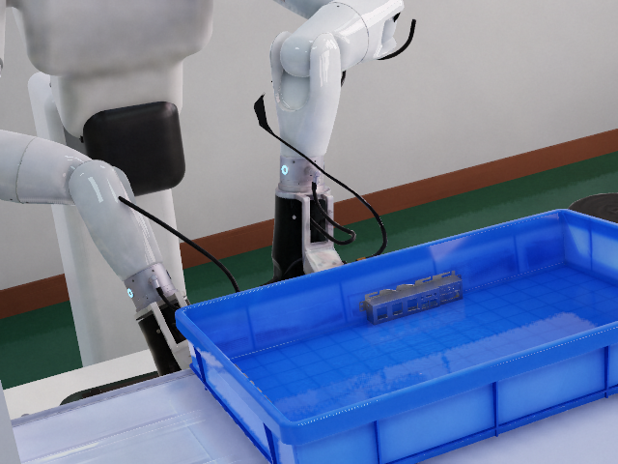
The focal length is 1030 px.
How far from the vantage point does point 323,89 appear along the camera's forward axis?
1.33 meters

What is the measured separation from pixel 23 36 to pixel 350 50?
54.7 centimetres

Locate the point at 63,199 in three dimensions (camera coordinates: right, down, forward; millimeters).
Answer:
(-329, -43, 1376)

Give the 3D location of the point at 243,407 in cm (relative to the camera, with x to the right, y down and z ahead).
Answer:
(-6.3, 16.9, 98.9)

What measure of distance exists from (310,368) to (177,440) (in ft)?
0.59

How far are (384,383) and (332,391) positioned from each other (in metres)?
0.06

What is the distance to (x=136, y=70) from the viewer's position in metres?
1.68

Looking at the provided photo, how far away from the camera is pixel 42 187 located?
1366mm

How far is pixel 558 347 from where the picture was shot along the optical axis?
937mm

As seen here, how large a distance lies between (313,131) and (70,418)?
48.8cm

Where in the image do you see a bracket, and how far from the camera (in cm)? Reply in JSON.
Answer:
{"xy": [455, 285], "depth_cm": 125.8}

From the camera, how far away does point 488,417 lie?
0.94 meters

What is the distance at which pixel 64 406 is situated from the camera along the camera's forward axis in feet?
3.68

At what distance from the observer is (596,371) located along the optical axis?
0.97 m

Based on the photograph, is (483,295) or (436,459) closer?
(436,459)

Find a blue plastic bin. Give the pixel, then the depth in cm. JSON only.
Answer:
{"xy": [564, 288], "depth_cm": 125.9}

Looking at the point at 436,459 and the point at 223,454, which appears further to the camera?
the point at 223,454

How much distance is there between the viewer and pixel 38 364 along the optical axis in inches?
121.79
